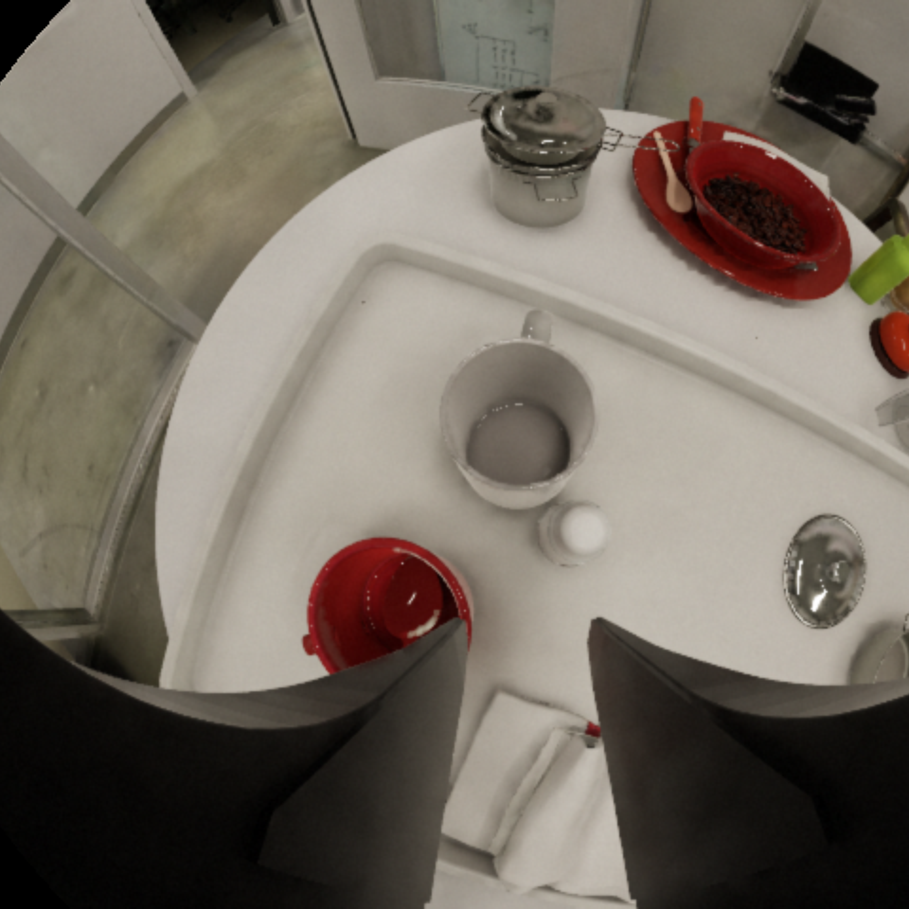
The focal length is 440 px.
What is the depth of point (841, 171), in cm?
79.9
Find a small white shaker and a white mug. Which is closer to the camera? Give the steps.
Small white shaker: at (580, 542), depth ~ 22.8 cm
White mug: at (527, 421), depth ~ 31.0 cm
Compare the depths: 22.8 < 31.0
Answer: small white shaker
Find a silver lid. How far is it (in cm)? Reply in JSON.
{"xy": [837, 586], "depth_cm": 27.9}
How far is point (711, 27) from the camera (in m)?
0.619
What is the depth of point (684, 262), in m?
0.357
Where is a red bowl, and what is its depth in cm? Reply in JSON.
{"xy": [750, 160], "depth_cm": 34.1}
